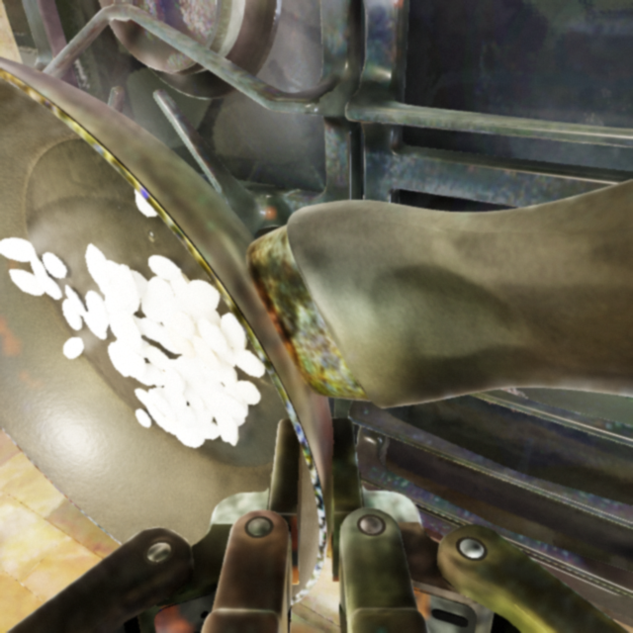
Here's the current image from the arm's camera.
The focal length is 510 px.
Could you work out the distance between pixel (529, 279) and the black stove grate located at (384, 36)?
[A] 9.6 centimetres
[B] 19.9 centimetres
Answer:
B
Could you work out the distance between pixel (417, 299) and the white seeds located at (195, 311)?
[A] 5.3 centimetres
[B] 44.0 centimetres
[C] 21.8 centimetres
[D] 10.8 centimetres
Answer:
D
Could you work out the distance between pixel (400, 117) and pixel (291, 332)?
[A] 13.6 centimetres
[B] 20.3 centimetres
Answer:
A
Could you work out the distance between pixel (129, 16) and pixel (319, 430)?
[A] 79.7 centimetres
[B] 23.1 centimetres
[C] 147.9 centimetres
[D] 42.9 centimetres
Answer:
B
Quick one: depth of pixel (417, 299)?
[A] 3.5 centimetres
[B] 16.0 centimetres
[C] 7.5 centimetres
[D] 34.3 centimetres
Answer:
C
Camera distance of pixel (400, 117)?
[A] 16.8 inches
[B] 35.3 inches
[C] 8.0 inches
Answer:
C
